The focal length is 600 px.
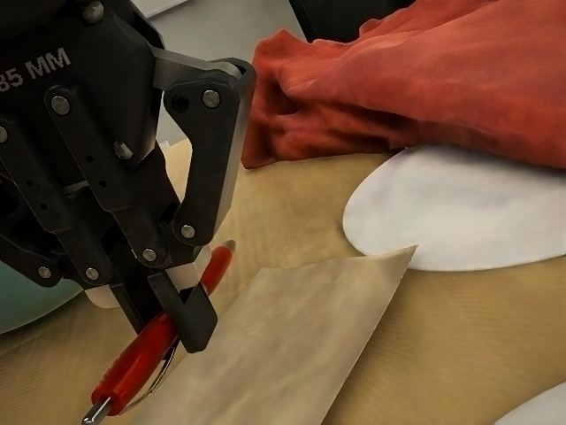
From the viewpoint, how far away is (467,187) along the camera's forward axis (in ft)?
0.99

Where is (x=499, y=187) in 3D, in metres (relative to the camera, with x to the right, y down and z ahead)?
(0.104, -0.012, 0.290)

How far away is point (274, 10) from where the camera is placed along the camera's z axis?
183.2 cm

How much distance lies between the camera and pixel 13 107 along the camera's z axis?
19.5cm

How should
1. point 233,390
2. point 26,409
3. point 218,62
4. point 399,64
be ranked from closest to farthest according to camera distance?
point 218,62 < point 233,390 < point 26,409 < point 399,64

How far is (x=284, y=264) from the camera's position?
334 mm

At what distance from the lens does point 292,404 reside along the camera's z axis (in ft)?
0.72

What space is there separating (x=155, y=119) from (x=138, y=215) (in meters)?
0.03

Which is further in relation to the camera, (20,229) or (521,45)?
(521,45)

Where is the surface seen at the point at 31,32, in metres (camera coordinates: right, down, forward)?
(-0.074, -0.053, 0.179)

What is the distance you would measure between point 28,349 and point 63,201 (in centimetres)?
20.4

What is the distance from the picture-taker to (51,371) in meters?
0.33

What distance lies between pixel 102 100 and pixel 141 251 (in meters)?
0.05

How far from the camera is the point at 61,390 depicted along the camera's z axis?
0.31 meters

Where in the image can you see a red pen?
(159,343)

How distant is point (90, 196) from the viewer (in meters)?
0.22

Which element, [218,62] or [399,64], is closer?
[218,62]

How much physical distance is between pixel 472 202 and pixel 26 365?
0.26 metres
